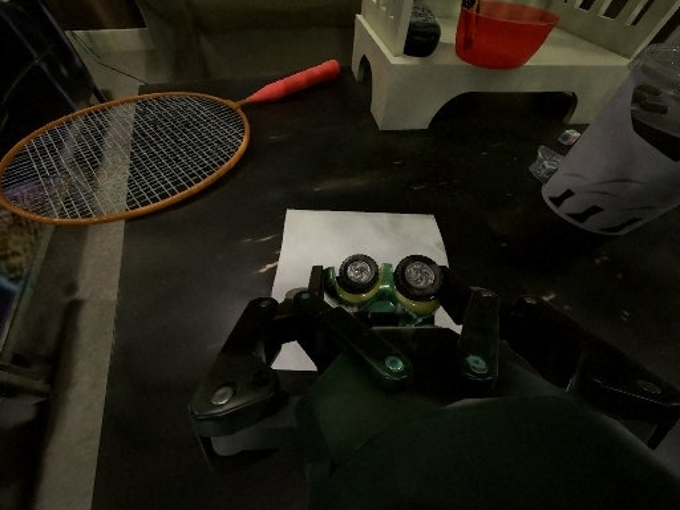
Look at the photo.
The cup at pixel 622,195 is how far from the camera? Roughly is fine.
The camera is 6 in from the cup at pixel 622,195.

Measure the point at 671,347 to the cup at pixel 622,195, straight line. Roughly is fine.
I'd say 6 in.

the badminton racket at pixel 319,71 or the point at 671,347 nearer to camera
Going with the point at 671,347.

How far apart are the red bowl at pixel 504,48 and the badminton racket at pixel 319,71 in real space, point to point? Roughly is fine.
12 in or so.

